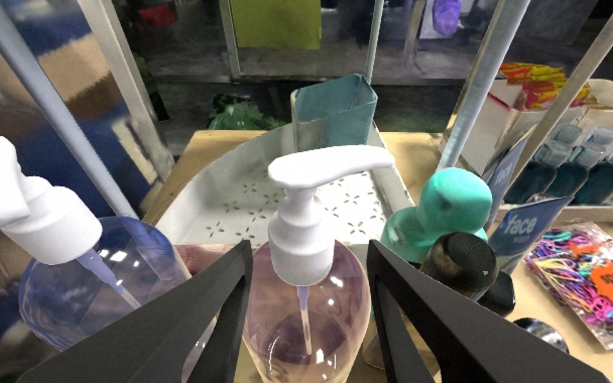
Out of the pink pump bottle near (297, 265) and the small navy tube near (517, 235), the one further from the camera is the small navy tube.
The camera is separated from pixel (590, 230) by 12 inches.
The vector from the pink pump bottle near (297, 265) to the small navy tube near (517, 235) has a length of 8 inches.
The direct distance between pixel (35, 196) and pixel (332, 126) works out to 10 inches.
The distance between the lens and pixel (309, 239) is 4 inches.
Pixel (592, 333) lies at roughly 9 inches from the camera.
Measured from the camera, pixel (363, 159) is 3 inches away.
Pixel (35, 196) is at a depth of 4 inches.
